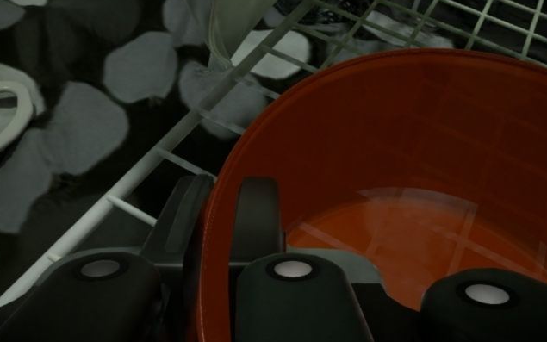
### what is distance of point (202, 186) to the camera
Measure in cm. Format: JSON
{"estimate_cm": 9.1}

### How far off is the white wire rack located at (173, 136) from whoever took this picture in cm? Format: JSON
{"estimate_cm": 20.2}

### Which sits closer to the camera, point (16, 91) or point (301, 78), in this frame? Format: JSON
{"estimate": "point (16, 91)"}

